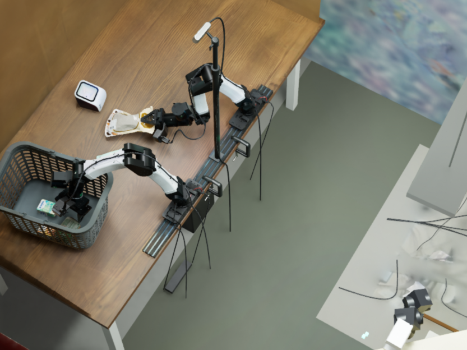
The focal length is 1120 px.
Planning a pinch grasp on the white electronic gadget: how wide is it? about 0.13 meters
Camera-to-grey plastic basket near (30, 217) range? about 4.20 meters
